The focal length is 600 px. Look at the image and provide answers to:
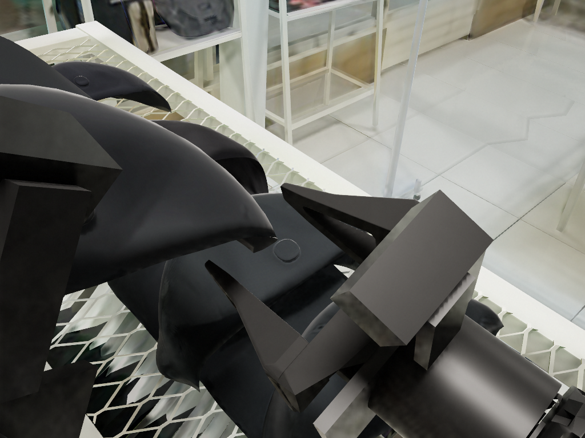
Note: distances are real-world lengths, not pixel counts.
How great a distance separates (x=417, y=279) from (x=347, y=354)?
7.5 cm

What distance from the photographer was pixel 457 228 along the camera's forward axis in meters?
0.178

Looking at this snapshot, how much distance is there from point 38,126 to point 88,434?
0.341m

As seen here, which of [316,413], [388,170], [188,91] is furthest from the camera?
[388,170]

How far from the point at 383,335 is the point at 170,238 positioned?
82 millimetres

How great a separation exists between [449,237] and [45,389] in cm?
12.1

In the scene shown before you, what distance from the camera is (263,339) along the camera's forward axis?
0.245m

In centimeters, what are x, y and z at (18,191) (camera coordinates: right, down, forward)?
(-5.2, -0.5, 11.5)

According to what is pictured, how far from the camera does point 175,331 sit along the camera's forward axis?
0.414m

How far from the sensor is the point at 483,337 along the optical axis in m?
0.240

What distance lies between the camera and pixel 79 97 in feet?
0.746

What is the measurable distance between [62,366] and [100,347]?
556 millimetres

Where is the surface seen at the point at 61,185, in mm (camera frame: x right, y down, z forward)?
(-49, -7, 129)

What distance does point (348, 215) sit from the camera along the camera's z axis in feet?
0.888

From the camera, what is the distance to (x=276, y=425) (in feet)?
1.293

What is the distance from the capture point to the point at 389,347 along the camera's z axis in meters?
0.232

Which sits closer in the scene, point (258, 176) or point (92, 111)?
point (92, 111)

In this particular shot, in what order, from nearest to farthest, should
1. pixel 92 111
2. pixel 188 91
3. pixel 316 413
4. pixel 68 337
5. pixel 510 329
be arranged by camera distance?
pixel 92 111 → pixel 316 413 → pixel 510 329 → pixel 68 337 → pixel 188 91

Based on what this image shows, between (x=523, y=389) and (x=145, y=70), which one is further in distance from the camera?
(x=145, y=70)

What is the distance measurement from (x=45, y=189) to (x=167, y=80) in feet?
2.434

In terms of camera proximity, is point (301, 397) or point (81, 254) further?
point (301, 397)

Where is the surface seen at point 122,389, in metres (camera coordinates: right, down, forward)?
(-0.188, 0.189, 0.666)

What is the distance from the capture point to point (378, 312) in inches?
6.64
